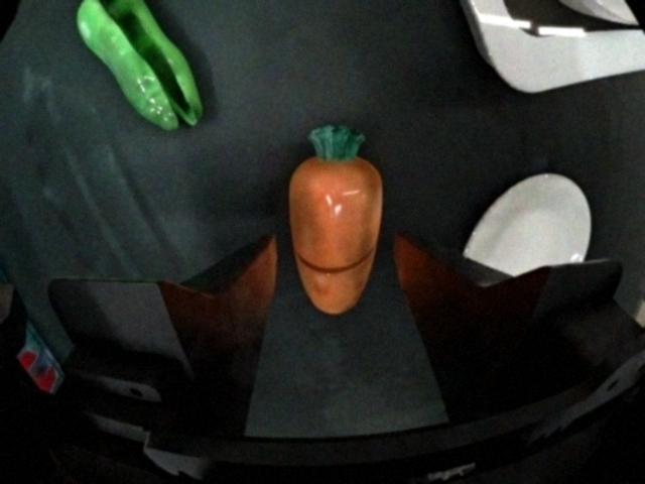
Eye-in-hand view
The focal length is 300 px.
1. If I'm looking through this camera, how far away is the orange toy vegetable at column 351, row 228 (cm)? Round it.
roughly 10 centimeters
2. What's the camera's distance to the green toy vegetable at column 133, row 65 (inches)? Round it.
roughly 3 inches
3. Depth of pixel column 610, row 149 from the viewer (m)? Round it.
roughly 0.12 meters
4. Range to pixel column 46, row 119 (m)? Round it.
roughly 0.10 meters
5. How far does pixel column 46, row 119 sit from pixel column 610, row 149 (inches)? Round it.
roughly 13 inches
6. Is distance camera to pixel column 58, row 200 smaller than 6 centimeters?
no
